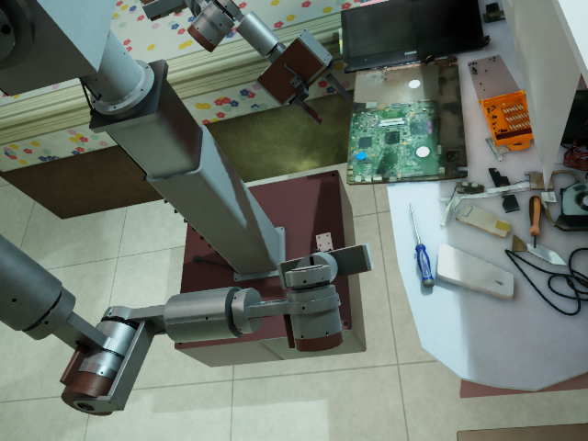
gripper opening for the white tapered box seen at (x=497, y=285): 2.3 inches
the white tapered box seen at (x=497, y=285) z-depth: 34.0 inches
farther from viewpoint the orange bit holder tray seen at (x=521, y=133) vs the black laptop screen: the black laptop screen
